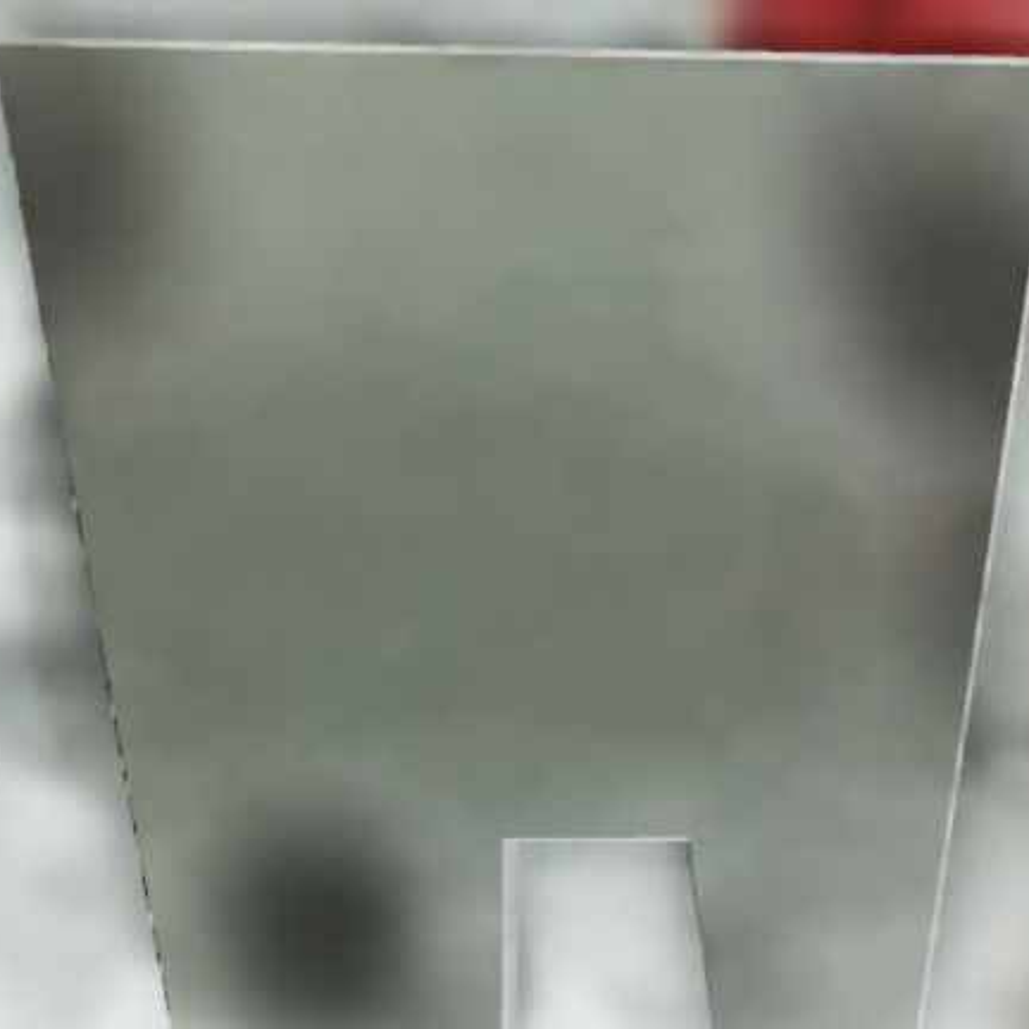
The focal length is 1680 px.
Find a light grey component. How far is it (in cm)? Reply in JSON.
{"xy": [394, 432], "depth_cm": 9.2}
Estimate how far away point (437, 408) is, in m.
0.09
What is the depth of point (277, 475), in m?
0.09
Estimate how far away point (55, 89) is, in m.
0.09
